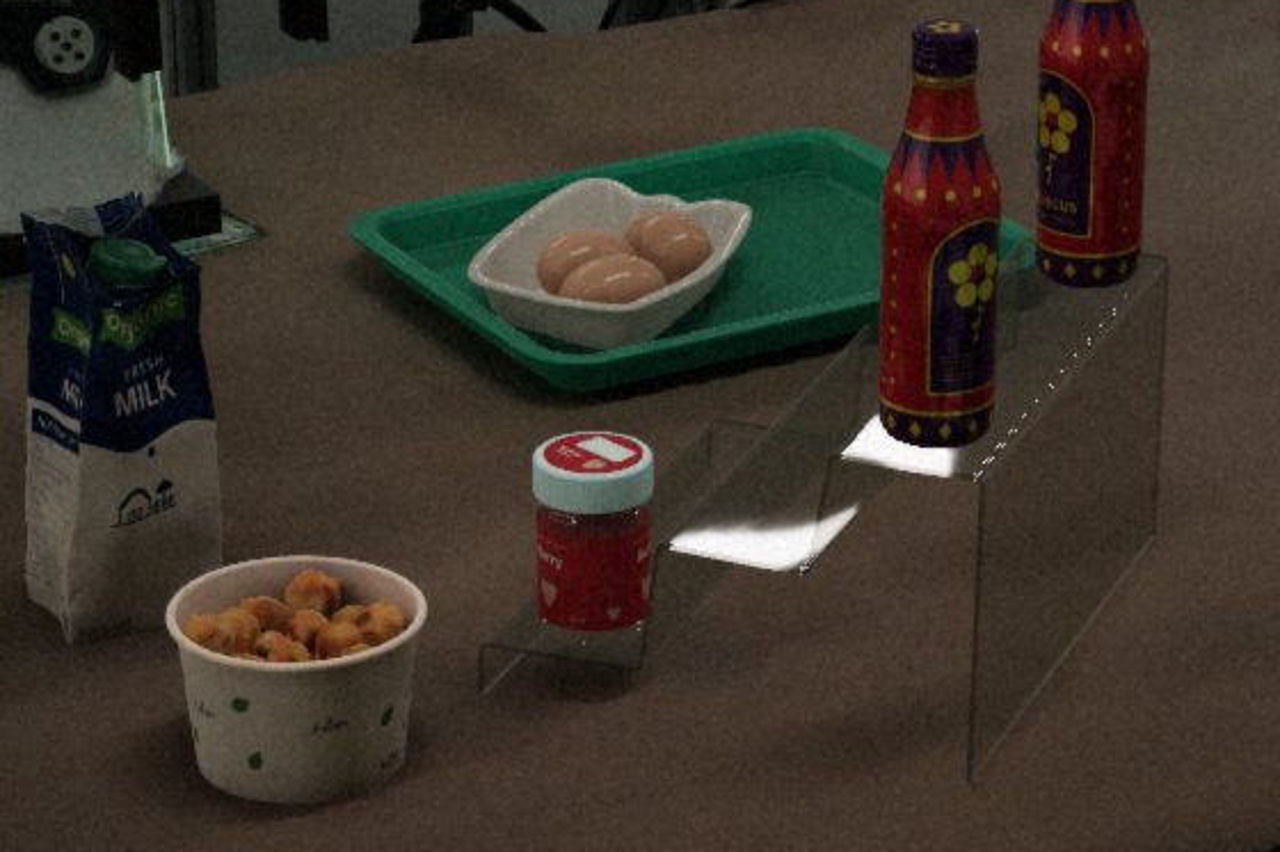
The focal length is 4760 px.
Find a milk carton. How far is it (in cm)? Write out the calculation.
Position in the image: (147, 421)
Endpoints: (116, 198), (124, 634)
Apparent size = √((124 - 116)² + (634 - 198)²) = 436 px
Physical size ≈ 20.6 cm
Distance from the camera = focal length × physical size / apparent size = 4760 × 20.6 / 436 = 224.9 cm
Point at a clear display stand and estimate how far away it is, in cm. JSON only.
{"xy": [1043, 553], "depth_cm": 216.2}
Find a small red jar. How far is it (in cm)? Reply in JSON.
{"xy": [590, 597], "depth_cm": 216.2}
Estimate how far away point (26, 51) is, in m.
2.640
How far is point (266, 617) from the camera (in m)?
2.133
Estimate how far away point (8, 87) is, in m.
2.651
